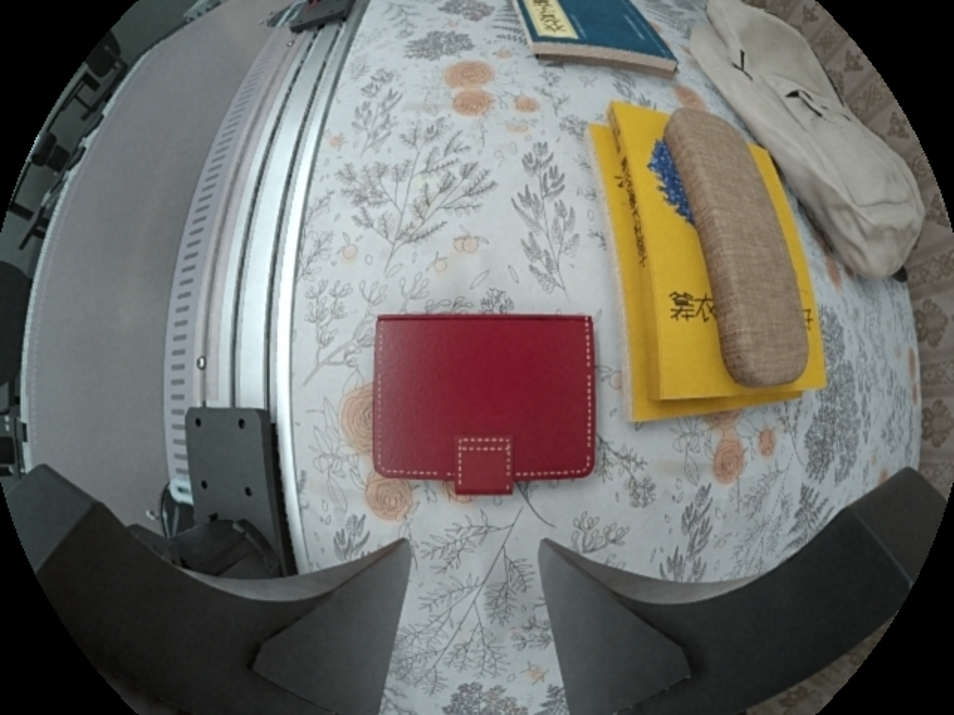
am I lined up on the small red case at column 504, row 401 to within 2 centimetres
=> No.
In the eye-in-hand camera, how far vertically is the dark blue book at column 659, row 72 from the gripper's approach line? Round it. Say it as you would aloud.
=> Up by twenty-six centimetres.
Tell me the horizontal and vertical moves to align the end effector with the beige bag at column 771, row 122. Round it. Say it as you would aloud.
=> Right by twenty-six centimetres, up by twenty-three centimetres.
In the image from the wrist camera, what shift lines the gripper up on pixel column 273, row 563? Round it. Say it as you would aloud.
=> Left by eleven centimetres, down by six centimetres.
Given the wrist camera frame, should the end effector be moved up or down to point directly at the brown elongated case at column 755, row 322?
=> Up.
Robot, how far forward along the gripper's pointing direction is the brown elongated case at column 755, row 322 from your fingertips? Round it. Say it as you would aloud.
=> Four centimetres.
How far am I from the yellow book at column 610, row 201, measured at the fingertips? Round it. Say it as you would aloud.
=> Eighteen centimetres.
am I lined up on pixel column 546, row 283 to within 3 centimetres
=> No.
